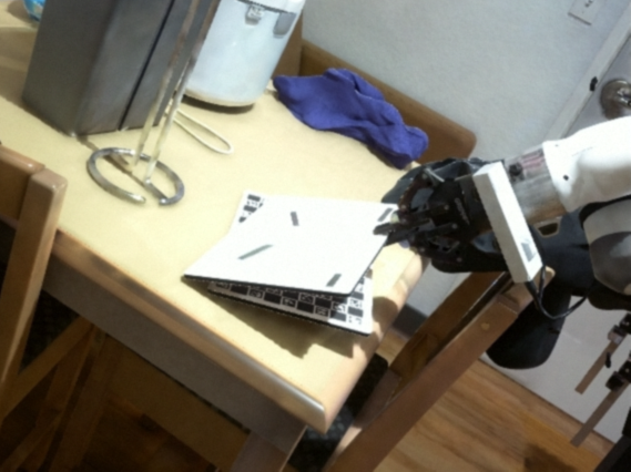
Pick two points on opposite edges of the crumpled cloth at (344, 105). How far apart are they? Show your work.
Real size ~ 32.5 cm
Edges: (279, 75), (428, 145)
Size in pixels = sqrt((428 - 279)**2 + (145 - 75)**2) = 165 px
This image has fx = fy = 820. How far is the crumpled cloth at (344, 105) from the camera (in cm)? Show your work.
Depth = focal length * real size / size in pixels = 820 * 32.5 / 165 = 161.5 cm
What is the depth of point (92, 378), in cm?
135.4
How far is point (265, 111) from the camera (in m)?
1.561
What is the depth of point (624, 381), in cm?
147.2
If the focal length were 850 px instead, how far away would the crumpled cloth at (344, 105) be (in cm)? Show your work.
Depth = focal length * real size / size in pixels = 850 * 32.5 / 165 = 167.4 cm
